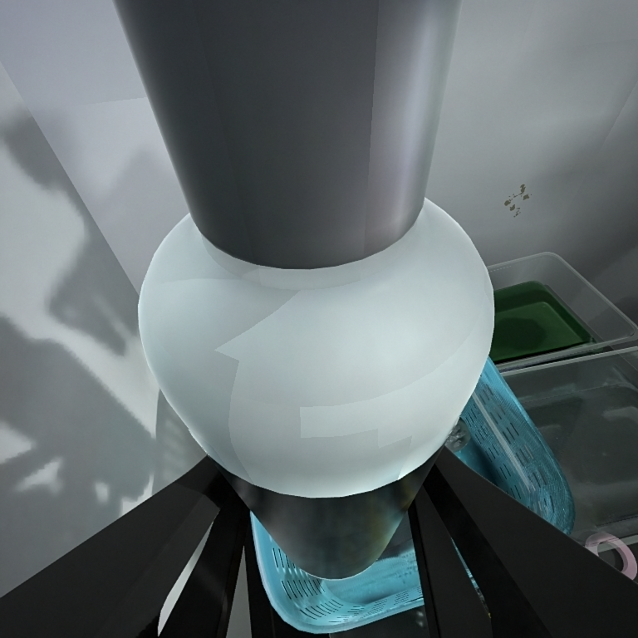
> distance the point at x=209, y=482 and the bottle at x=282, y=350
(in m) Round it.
about 0.06m
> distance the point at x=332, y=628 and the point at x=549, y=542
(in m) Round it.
about 0.17m
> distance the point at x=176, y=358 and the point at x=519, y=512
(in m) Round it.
about 0.06m
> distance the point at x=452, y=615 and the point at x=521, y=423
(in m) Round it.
about 0.20m
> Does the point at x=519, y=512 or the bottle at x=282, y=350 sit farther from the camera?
the point at x=519, y=512
